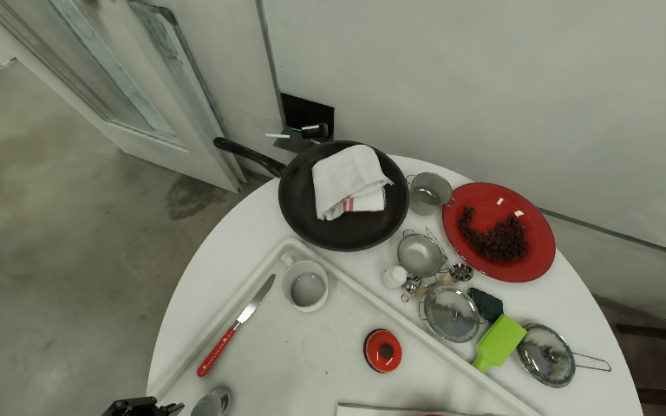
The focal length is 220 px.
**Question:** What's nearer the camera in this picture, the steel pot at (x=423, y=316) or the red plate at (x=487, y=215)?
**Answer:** steel pot

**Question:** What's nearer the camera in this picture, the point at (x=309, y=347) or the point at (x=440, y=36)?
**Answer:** point at (x=309, y=347)

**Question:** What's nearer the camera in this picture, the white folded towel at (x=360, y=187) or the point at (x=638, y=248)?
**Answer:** white folded towel at (x=360, y=187)

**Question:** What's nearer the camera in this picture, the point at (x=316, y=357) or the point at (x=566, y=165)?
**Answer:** point at (x=316, y=357)

